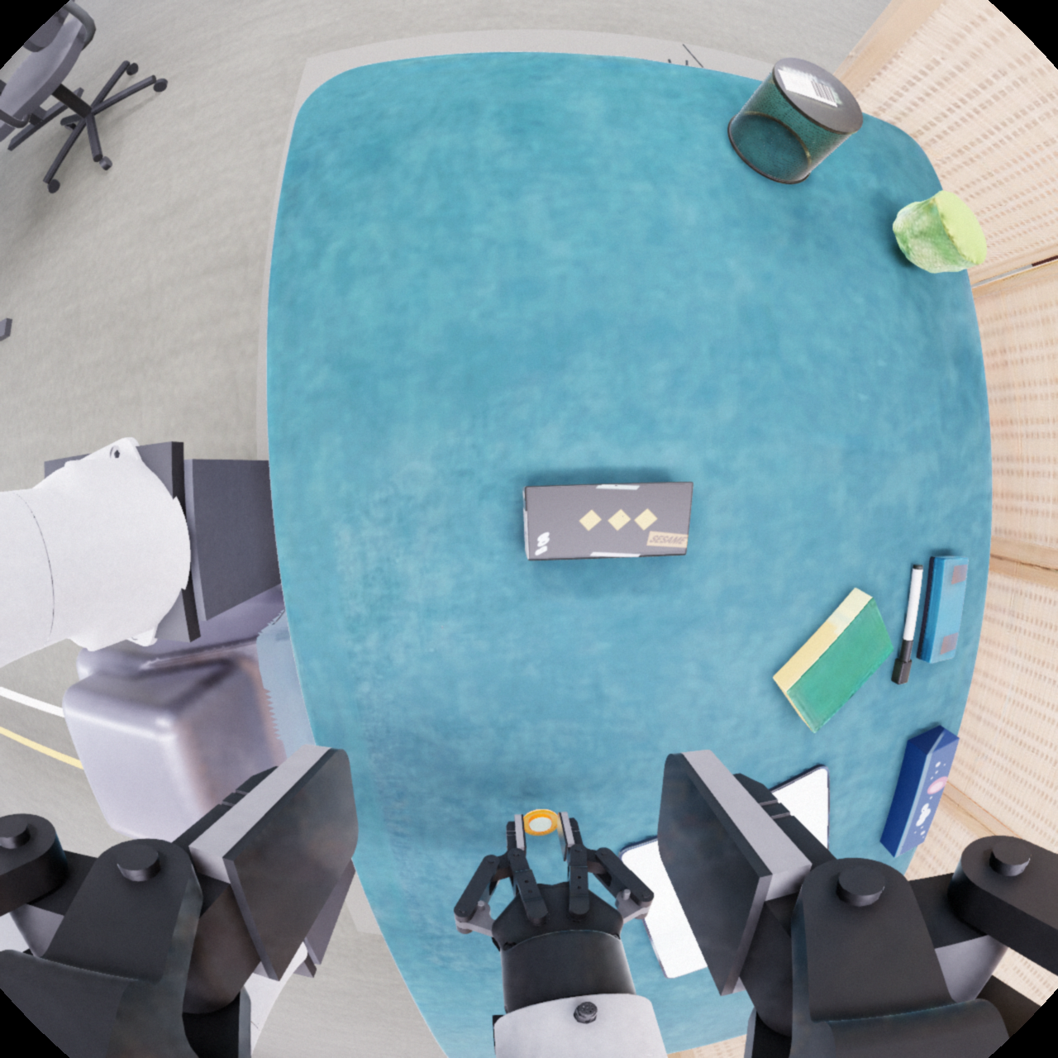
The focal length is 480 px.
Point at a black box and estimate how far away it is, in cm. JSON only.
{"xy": [648, 527], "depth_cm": 31.3}
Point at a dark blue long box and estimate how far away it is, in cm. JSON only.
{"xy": [912, 826], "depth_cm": 35.7}
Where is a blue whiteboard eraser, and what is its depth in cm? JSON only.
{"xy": [946, 593], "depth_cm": 33.8}
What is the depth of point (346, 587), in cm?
34.8
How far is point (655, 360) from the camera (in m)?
0.333
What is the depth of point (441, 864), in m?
0.382
